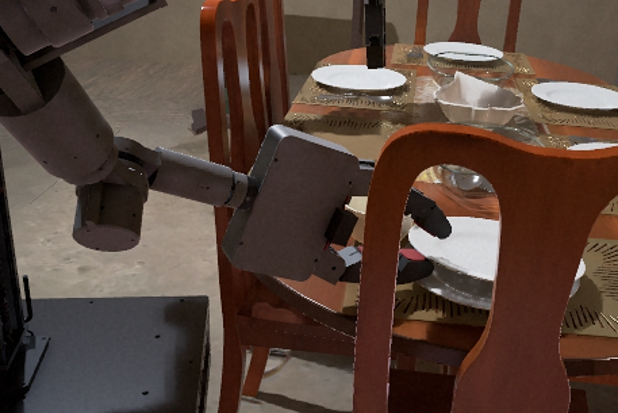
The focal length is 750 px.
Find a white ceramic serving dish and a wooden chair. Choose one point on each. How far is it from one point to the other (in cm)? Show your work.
White ceramic serving dish: pixel (456, 100), depth ≈ 189.7 cm
Wooden chair: pixel (528, 364), depth ≈ 88.1 cm
Offset across the image ≈ 43.2 cm
Depth offset = 189.7 - 88.1 = 101.6 cm
Total distance = √(offset across the image² + depth offset²) = √(43.2² + 101.6²) = 110.4 cm
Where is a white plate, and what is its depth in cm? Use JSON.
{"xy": [583, 94], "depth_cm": 212.7}
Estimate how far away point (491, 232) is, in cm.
120.7
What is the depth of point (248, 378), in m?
2.032
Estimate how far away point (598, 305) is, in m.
1.067
